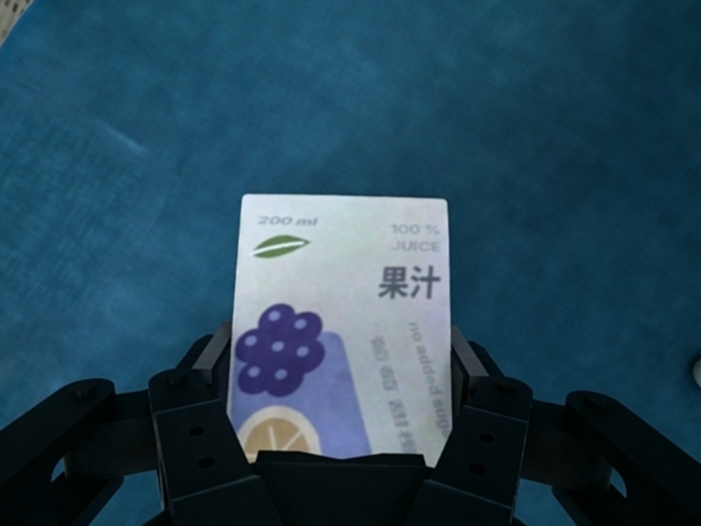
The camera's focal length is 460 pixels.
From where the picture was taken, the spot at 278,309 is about 5.1 inches away.
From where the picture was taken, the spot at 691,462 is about 3.3 inches away.
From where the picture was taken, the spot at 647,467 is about 3.2 inches away.
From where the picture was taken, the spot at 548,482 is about 4.1 inches away.
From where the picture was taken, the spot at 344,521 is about 2.7 inches away.
